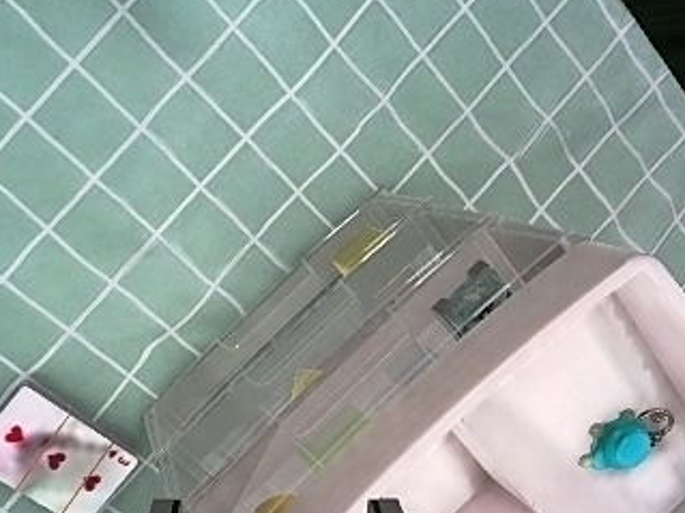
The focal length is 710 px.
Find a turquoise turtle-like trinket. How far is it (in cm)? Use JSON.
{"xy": [632, 445], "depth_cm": 29.5}
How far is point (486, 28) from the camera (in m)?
0.43
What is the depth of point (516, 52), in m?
0.44
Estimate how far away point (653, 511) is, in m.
0.33
